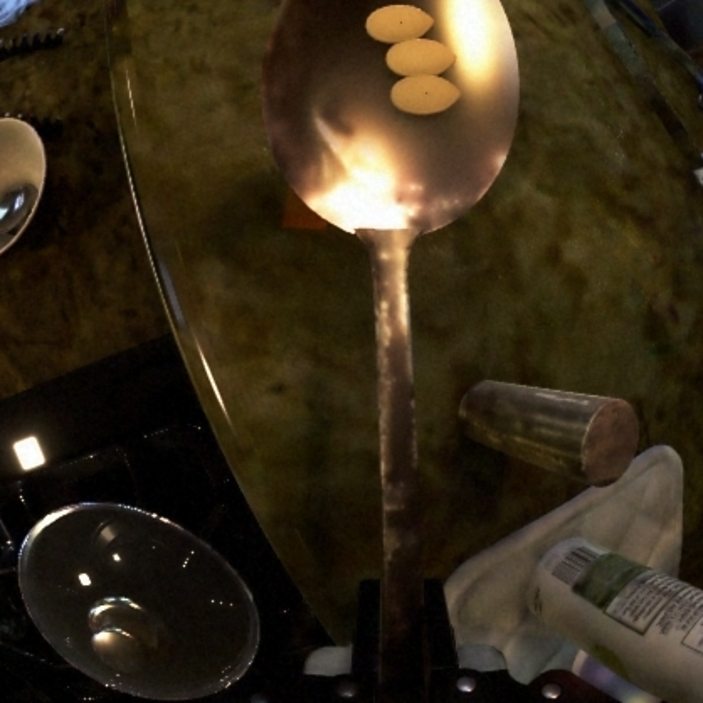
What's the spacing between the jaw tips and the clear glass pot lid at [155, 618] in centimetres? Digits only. 21.5
